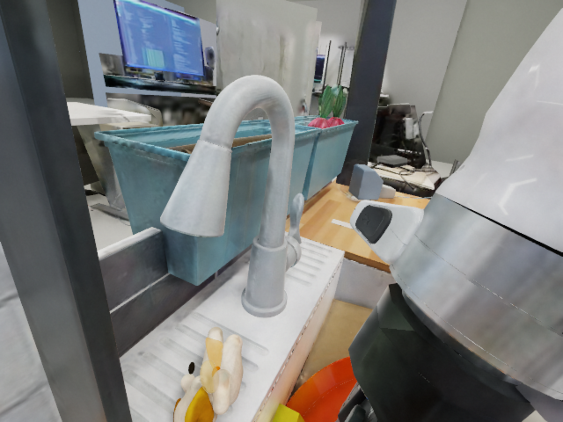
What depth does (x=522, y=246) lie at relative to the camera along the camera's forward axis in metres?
0.10

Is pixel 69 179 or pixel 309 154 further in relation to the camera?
pixel 309 154

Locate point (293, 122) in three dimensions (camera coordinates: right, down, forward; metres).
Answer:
(0.009, -0.070, 0.217)

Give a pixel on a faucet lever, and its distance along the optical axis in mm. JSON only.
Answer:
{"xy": [295, 206], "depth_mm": 301}

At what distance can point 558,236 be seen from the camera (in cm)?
8.9

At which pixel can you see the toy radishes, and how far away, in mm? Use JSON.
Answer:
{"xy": [327, 99], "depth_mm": 509}

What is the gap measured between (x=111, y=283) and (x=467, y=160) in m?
0.23

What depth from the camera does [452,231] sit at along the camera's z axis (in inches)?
4.46

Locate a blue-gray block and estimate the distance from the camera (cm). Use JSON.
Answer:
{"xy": [365, 181], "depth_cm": 62.2}

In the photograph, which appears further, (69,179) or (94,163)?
(94,163)

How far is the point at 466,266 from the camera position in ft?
0.34

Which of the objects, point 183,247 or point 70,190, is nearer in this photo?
point 70,190

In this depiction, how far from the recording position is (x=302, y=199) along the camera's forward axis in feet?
0.99

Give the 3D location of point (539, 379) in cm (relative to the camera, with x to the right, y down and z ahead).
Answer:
(9.0, 5.8, 9.5)

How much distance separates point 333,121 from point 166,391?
0.54 metres

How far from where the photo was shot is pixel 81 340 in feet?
0.35

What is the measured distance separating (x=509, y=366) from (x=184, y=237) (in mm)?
203

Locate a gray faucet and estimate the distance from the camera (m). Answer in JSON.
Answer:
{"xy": [197, 189], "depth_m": 0.154}

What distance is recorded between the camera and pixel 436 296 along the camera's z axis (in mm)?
112

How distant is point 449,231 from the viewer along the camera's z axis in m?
0.11

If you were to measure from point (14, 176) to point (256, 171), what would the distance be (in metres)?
0.19
